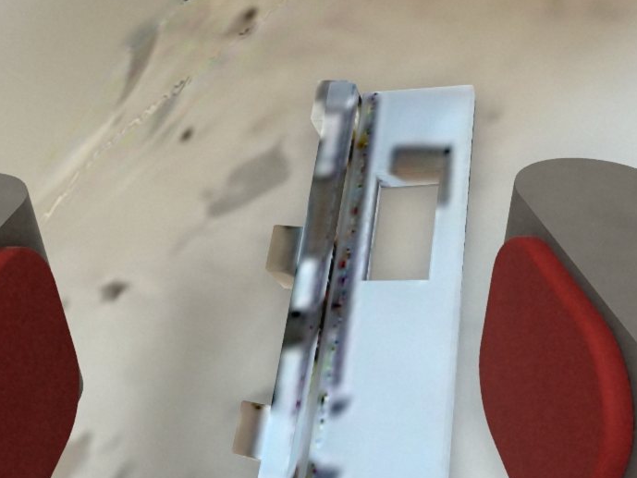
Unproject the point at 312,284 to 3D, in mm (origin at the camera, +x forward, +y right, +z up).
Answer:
(129, -1, -9)

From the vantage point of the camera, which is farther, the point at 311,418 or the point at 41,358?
the point at 311,418

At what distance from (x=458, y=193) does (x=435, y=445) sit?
53 mm

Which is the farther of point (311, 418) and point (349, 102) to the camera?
point (349, 102)

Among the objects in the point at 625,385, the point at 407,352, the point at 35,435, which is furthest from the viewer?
the point at 407,352

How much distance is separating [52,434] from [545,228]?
0.219 ft

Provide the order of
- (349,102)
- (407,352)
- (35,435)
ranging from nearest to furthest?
1. (35,435)
2. (407,352)
3. (349,102)

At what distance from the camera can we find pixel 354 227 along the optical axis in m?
0.140

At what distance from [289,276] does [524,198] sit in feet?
0.228

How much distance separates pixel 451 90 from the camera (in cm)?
14.8

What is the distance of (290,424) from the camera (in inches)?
4.62

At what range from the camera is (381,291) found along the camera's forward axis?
131 millimetres

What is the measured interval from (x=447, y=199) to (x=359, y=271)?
0.080ft

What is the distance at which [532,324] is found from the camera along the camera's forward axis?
70 millimetres

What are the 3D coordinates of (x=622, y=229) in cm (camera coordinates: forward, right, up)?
(7.0, 3.4, 0.1)

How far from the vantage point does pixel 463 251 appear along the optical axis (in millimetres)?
134

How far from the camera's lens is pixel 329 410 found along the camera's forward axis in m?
0.124

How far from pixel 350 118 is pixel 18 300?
0.303ft

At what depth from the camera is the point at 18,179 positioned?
0.084 meters

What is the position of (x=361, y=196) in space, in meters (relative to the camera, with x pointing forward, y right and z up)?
(0.143, 0.010, 0.010)

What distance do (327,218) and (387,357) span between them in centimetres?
3.2

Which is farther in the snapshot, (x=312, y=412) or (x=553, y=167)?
(x=312, y=412)

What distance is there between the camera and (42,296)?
0.256 ft
